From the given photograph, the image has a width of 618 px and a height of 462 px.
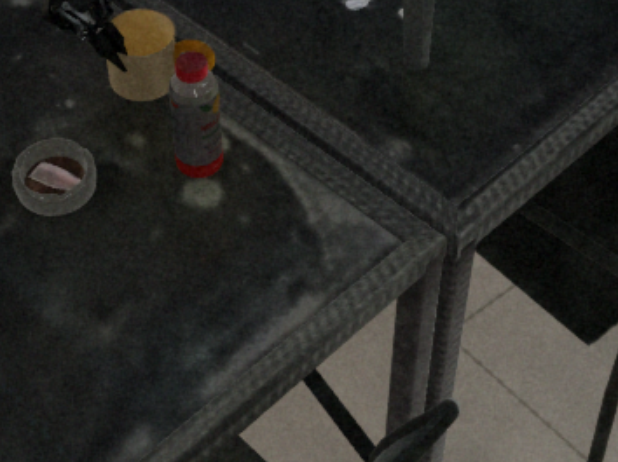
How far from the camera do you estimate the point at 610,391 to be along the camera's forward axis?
1.903 metres

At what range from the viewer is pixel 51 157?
1752 millimetres

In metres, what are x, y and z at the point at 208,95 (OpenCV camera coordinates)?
(-0.119, -0.162, 1.639)

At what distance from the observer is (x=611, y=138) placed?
2159 millimetres

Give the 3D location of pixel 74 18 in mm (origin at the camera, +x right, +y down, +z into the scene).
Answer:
(-285, -259, 1665)

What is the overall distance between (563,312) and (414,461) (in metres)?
0.675

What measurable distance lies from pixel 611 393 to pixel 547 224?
275 mm

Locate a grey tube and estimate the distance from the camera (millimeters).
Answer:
(418, 40), 1833 millimeters

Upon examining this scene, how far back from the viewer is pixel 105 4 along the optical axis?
5.569 feet

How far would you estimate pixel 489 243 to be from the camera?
203.3 centimetres

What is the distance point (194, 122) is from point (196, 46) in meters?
0.120

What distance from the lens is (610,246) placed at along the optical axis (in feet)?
6.682

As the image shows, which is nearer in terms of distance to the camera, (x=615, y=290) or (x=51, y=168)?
(x=51, y=168)

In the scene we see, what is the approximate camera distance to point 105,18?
169.3 centimetres

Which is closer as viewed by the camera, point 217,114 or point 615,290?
point 217,114

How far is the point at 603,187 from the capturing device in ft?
6.896

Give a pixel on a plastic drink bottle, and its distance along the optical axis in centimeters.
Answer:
(208, 159), 171.8 centimeters

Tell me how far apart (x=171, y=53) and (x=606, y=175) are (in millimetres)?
737

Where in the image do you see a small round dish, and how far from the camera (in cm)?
[44, 194], 168.5 cm
